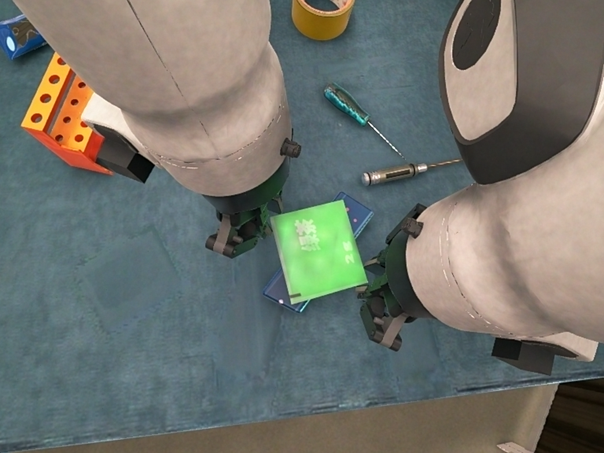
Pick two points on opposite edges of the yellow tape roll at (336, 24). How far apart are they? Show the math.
Real size ≈ 8.6 cm
Opposite edges: (292, 20), (348, 20)
Apparent size = 348 - 292 = 56 px
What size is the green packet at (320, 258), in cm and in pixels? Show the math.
Real size ≈ 9.7 cm
Opposite edges: (308, 208), (329, 293)
Apparent size = √((329 - 308)² + (293 - 208)²) = 88 px
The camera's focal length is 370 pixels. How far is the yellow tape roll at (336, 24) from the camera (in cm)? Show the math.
Distance = focal length × real size / apparent size = 370 × 8.6 / 56 = 56.8 cm
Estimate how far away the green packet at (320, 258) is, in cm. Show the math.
Distance = focal length × real size / apparent size = 370 × 9.7 / 88 = 40.8 cm
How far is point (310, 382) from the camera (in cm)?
44.7
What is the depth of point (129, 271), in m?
0.46
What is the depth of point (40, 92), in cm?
40.4
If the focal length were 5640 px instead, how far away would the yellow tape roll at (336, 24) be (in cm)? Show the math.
Distance = focal length × real size / apparent size = 5640 × 8.6 / 56 = 866.1 cm
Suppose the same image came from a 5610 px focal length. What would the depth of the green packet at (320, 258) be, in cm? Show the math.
Distance = focal length × real size / apparent size = 5610 × 9.7 / 88 = 618.4 cm
